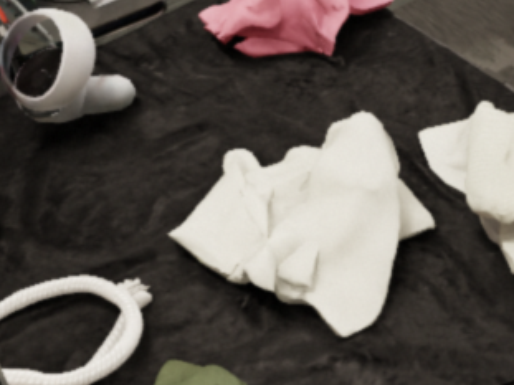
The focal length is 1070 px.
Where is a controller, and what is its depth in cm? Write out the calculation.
Position in the image: (65, 75)
Opposite edges: (18, 104), (94, 45)
Size in the image = √((94 - 18)² + (104 - 45)²) = 96 px
Real size ≈ 9.0 cm
Distance = focal length · real size / size in the image = 1070 · 9.0 / 96 = 100.3 cm
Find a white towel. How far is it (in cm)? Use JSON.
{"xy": [337, 197], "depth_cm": 88.0}
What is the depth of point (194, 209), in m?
0.972
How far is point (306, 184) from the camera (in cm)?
92.9
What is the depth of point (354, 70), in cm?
108.7
